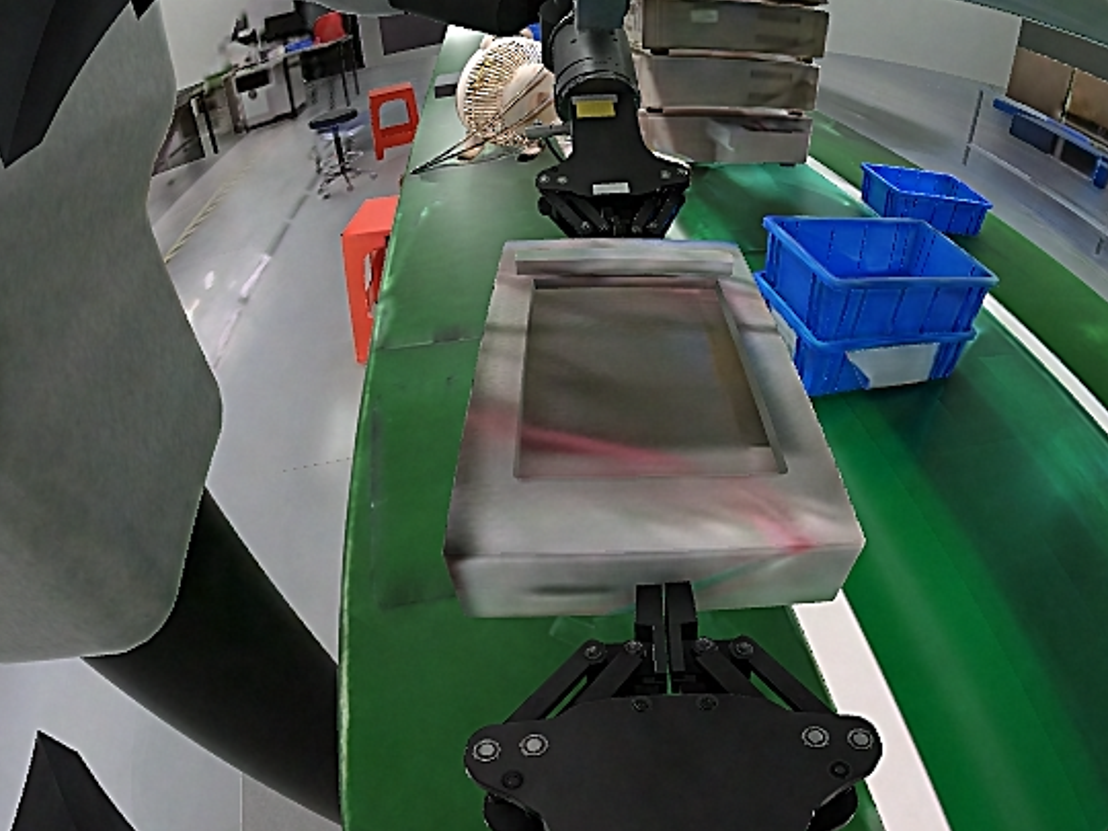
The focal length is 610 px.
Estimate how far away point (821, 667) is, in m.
0.36
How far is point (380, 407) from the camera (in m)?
0.53
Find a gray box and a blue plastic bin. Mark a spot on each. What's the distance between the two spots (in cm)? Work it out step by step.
Gray box: at (565, 511), depth: about 17.3 cm
Blue plastic bin: at (825, 286), depth: about 45.8 cm
Gap across the image: about 24.9 cm
Depth gap = 45.8 - 17.3 = 28.5 cm
Total distance = sqrt(gap across the image^2 + depth gap^2) = sqrt(24.9^2 + 28.5^2) = 37.8 cm
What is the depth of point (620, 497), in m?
0.18
